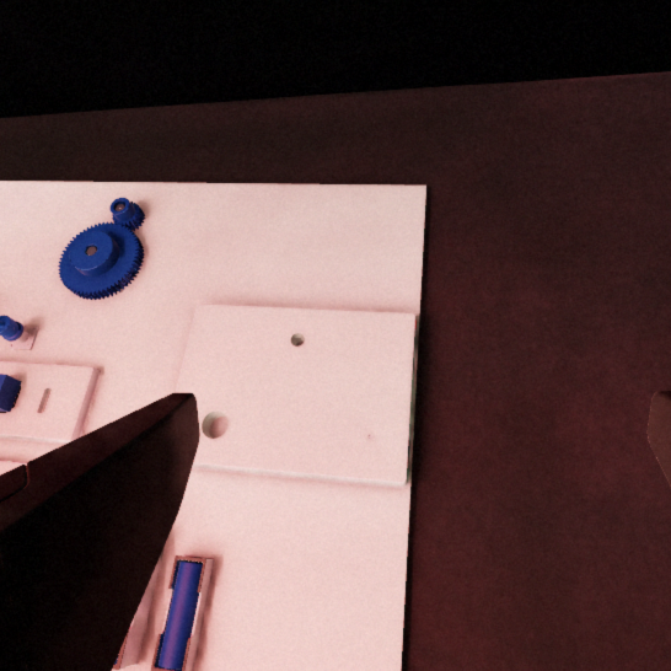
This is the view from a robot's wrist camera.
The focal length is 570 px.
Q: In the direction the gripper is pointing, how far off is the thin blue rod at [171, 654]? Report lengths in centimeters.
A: 12.8cm
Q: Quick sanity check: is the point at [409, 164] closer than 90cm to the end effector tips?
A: yes
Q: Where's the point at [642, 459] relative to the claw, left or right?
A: right
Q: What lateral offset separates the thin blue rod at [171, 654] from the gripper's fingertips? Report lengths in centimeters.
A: left 11.0cm
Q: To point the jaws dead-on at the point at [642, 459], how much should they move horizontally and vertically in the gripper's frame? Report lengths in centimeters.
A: right 15.1cm, down 13.7cm
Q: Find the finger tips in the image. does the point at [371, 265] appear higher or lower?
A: higher
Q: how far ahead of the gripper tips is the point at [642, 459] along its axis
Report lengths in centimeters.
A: 19.6cm
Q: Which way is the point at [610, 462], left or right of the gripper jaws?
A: right
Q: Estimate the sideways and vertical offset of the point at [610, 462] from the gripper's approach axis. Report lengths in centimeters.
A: right 13.3cm, down 13.9cm
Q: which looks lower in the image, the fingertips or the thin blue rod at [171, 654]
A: the thin blue rod at [171, 654]
